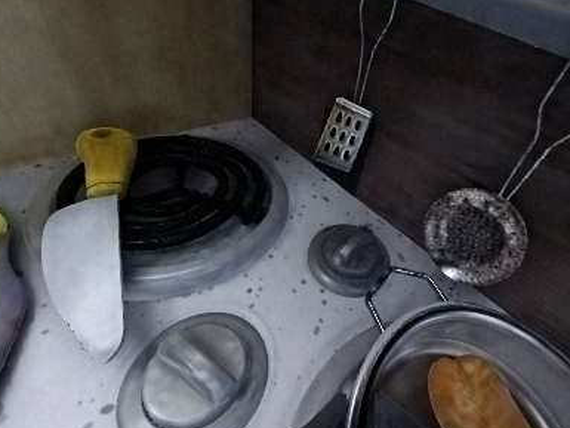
- Quick one: depth of the silver strainer ladle near [487, 268]?
a) 127 millimetres b) 451 millimetres c) 239 millimetres
- a) 127 millimetres
- please estimate depth for point [504, 261]
a) 85 millimetres b) 120 millimetres
- b) 120 millimetres
- How distant is the knife near [83, 236] from point [262, 397]?
a) 106 millimetres b) 53 millimetres
- a) 106 millimetres
- Does the stove knob near [187, 359] lie beyond 270 millimetres of the camera?
a) No b) Yes
- a) No
- Looking at this photo, would you say the knife near [83, 236] is nearer to the camera than point [262, 397]?
a) No b) Yes
- a) No
